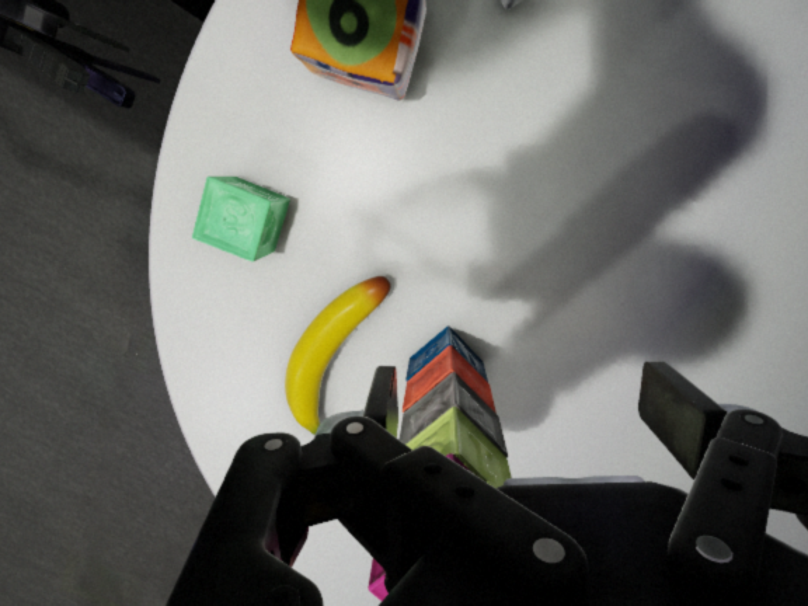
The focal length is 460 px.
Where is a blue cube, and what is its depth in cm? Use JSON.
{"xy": [469, 354], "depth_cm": 44.0}
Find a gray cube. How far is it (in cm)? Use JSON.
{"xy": [434, 410], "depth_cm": 32.0}
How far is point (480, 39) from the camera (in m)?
0.382
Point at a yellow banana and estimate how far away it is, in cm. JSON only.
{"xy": [312, 358], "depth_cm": 42.3}
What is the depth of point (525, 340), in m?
0.453
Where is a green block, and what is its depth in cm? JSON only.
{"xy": [250, 226], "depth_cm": 37.6}
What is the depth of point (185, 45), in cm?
104.9
